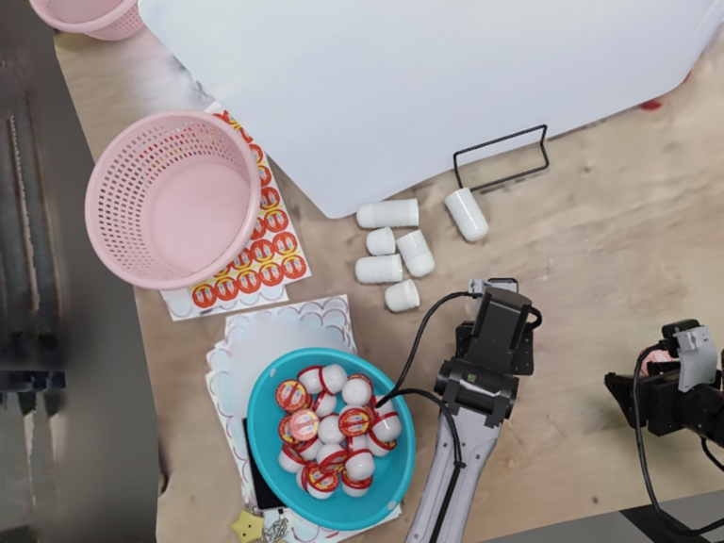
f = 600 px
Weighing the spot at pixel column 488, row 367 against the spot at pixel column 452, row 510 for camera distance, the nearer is the spot at pixel column 452, row 510.
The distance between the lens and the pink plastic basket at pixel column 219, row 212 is one hundred ten centimetres.
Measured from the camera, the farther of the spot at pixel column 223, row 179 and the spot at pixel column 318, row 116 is the spot at pixel column 223, row 179.
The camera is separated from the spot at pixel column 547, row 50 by seventy-four centimetres.
